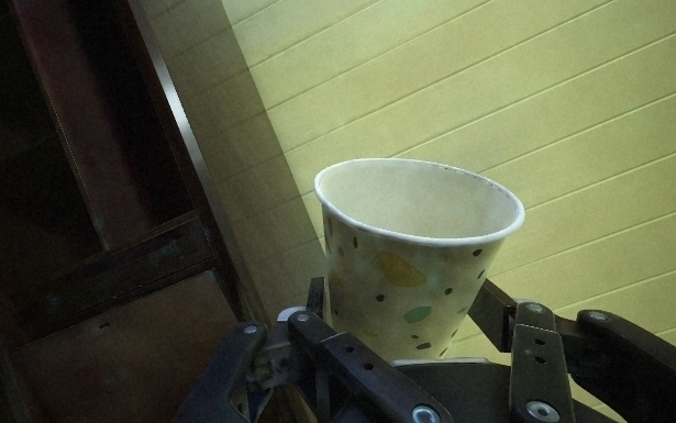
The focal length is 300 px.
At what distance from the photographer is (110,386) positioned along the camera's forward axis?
273 millimetres

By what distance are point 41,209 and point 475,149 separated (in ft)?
1.976

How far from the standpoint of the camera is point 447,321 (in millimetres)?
121

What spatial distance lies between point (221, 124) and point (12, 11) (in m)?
0.204

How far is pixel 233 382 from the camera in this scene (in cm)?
8.0

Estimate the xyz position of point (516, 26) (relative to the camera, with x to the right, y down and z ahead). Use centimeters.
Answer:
(28.2, -29.3, 48.0)

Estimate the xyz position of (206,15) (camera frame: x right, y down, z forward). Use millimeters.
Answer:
(-178, -263, 403)

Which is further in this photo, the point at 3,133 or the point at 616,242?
the point at 616,242

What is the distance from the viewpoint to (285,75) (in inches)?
21.03

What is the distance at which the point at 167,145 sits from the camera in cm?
41.2

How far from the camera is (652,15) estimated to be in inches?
17.88

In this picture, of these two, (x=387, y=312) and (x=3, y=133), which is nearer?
(x=387, y=312)

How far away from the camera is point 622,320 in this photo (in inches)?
4.09

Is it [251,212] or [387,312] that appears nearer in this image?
[387,312]

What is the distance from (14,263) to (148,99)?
0.245 metres

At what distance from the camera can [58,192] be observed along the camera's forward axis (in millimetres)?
377

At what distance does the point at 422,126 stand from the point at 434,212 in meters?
0.372
